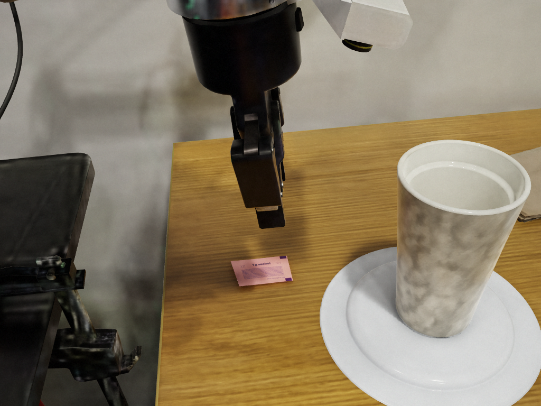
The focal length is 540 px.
- Relative to the camera, is the cup at (439, 286) nearer than the pink packet at (278, 265)? Yes or no?
- yes
- Compare the depth of point (194, 38) and point (34, 162); which is closer to the camera?
- point (194, 38)
- What is the distance between the camera and point (452, 276), in meters?
- 0.389 m
- What's the depth to point (225, 389), in meters?
- 0.429 m
- Identify whichever of point (296, 36) and point (313, 396) lies farther from the camera.
- point (313, 396)
- Between point (452, 276) and the pink packet at (278, 265), how far is it, in meters?
- 0.188 m
